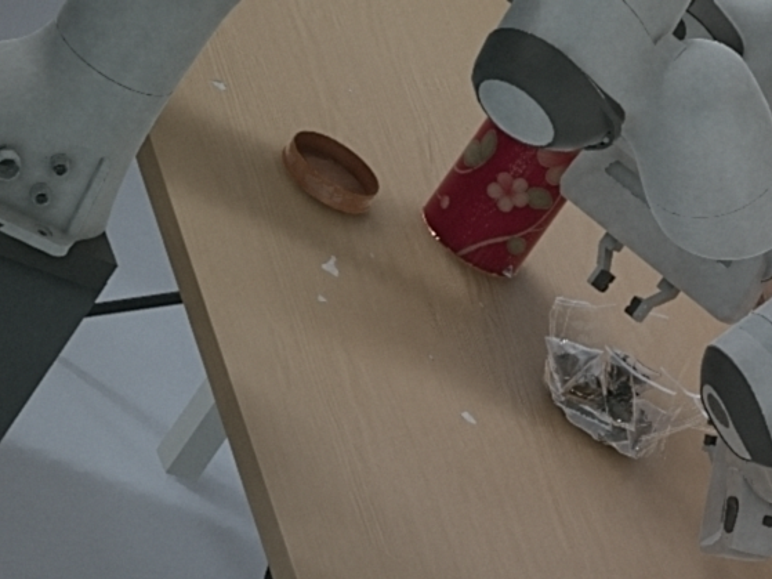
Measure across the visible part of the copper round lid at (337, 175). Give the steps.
Actual size ≈ 8.8 cm
Edge pixels: (288, 143), (372, 199)
Apparent size = √((372 − 288)² + (199 − 143)²) = 101 px
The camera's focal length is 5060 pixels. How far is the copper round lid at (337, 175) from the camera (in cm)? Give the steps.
Depth = focal length × actual size / apparent size = 5060 × 8.8 / 101 = 440.9 cm
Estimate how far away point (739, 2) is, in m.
4.279
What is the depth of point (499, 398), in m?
4.294
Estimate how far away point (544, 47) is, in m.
3.718
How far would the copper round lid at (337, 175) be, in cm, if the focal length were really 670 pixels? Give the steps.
Depth = focal length × actual size / apparent size = 670 × 8.8 / 101 = 58.4 cm
